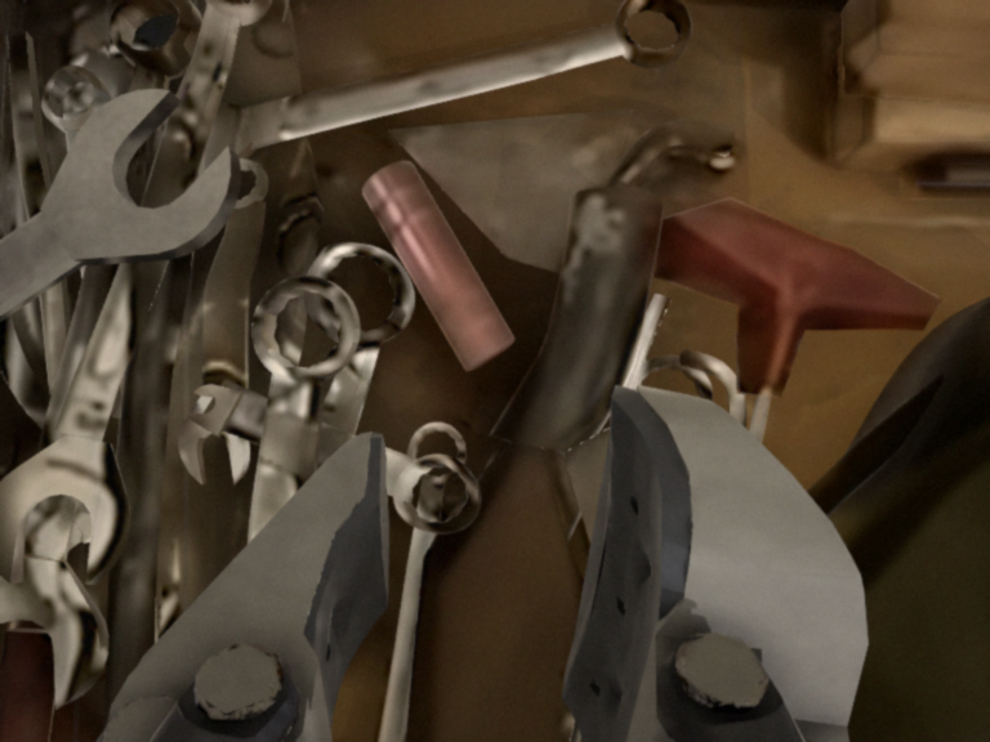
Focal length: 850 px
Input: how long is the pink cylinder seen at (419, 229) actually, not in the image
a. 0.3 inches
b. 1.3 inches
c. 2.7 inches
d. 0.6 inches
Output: c
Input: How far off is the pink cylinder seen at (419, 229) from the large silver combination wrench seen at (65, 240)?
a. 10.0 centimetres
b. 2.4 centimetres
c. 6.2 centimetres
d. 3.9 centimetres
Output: a
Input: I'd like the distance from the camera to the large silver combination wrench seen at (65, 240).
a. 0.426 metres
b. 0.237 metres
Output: b
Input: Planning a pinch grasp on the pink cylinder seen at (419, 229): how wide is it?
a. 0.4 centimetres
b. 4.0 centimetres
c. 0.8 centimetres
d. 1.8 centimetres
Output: d
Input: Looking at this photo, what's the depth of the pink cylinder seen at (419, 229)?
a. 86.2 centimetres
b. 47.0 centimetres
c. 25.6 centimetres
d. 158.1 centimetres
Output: c
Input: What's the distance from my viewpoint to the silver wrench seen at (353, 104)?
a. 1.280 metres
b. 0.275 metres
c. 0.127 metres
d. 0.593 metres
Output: b
